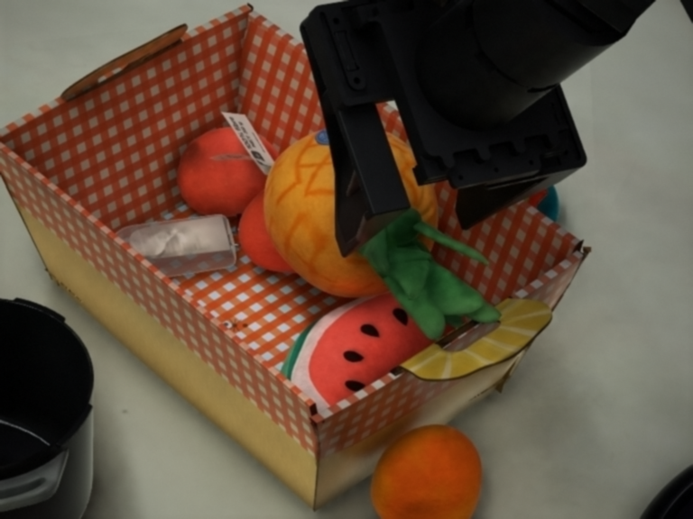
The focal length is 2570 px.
distance from the orange fruit near (x=425, y=475) to the spot at pixel (x=477, y=41) = 0.23 m
the orange fruit near (x=425, y=475) distance from viewpoint = 1.24 m
the spot at pixel (x=384, y=124) ↔ the spot at pixel (x=354, y=127) distance = 0.18 m
distance from camera to the spot at pixel (x=208, y=436) = 1.32 m
the spot at pixel (x=2, y=17) camera range = 1.56 m
distant one of the spot at pixel (x=477, y=41), the spot at pixel (x=244, y=265) = the spot at pixel (x=244, y=265)
the spot at pixel (x=354, y=127) distance from viewpoint = 1.18 m
camera range to the spot at pixel (x=384, y=124) = 1.36 m
